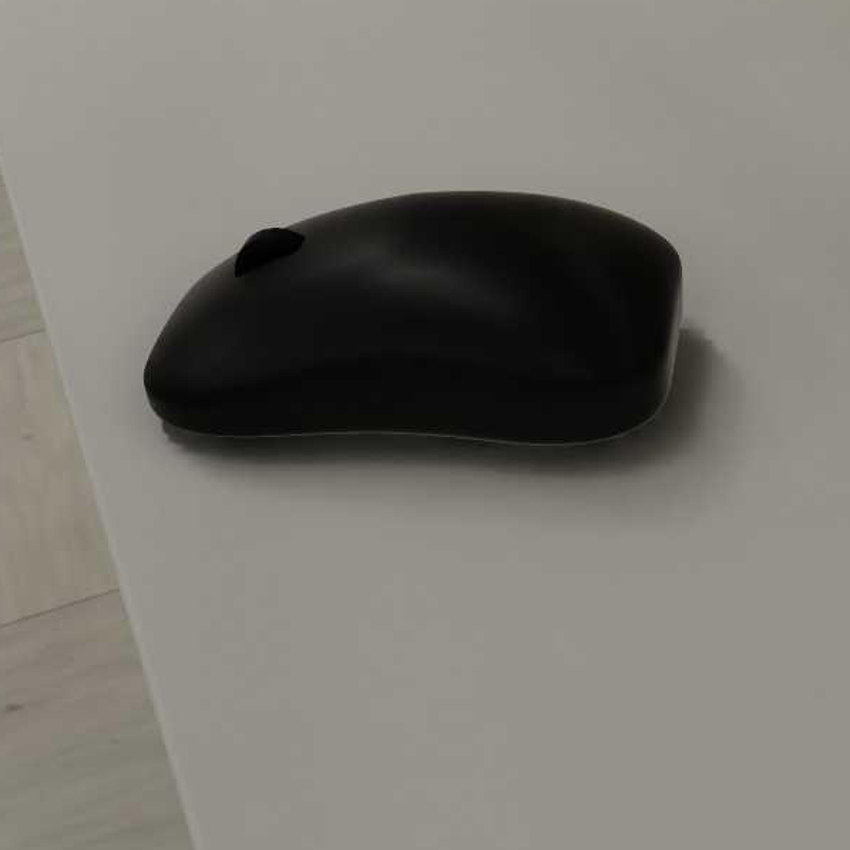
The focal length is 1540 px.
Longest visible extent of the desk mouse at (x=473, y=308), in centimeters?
roughly 11cm
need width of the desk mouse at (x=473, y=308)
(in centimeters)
roughly 5cm
